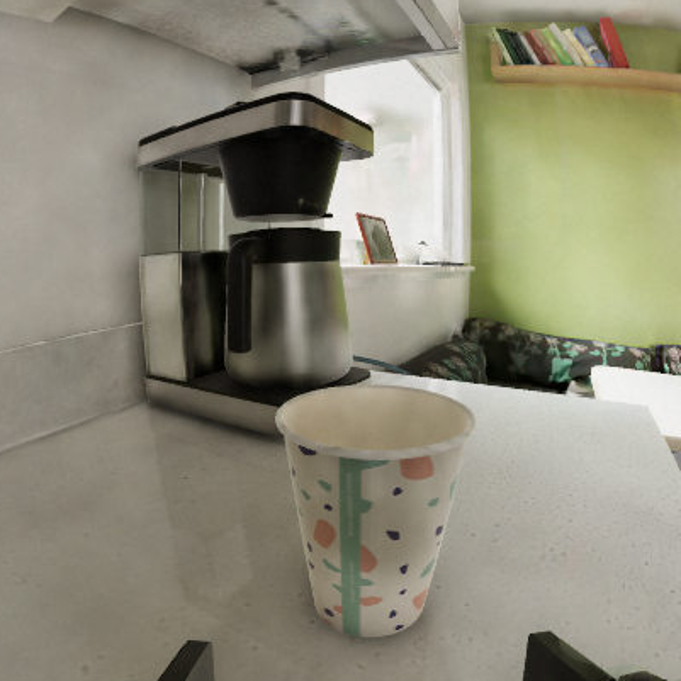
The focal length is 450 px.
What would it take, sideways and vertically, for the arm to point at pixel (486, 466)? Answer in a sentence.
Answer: For a straight-on approach to pixel (486, 466), shift the end effector 11.9 cm to the right and 4.4 cm up.
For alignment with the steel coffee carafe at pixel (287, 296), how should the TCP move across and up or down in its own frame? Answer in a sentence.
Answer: Pointing the fingers straight at the steel coffee carafe at pixel (287, 296) calls for a shift of 6.7 cm to the left and 21.6 cm up.
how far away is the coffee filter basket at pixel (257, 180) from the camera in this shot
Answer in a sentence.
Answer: From the lens, the coffee filter basket is about 42.9 cm away.
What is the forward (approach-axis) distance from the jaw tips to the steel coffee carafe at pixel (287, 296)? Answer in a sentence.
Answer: Projected onto the approach axis, the distance from the fingertips to the steel coffee carafe at pixel (287, 296) comes to 31.4 cm.
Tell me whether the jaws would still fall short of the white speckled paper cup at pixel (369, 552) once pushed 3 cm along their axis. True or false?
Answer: True.
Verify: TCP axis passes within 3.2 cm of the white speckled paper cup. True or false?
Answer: True.
